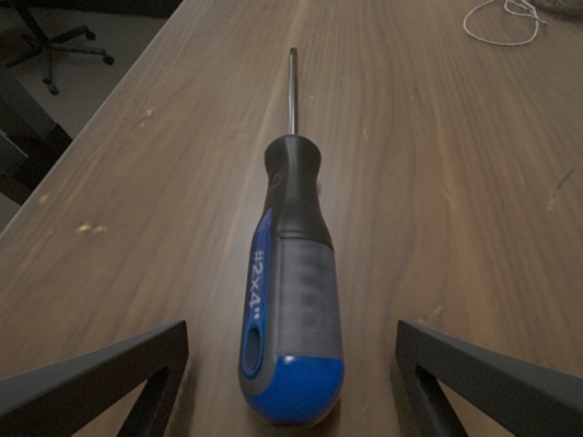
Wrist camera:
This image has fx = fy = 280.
camera-to-spot at pixel (102, 427) distance	0.094 m
the spot at pixel (135, 106) depth	0.180 m
the spot at pixel (431, 361) range from camera	0.070 m
camera range to the spot at pixel (253, 245)	0.102 m
sensor-to-spot at pixel (418, 195) distance	0.144 m
